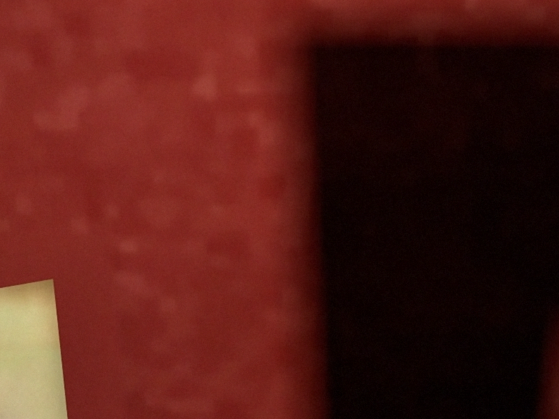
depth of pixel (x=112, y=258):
9.8 centimeters
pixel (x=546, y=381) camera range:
10.8 centimeters
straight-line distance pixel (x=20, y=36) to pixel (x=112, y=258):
2.4 centimeters
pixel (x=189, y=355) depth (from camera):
10.5 centimeters
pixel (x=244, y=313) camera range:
10.2 centimeters
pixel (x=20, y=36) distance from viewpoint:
8.6 centimeters
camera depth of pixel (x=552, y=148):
9.3 centimeters
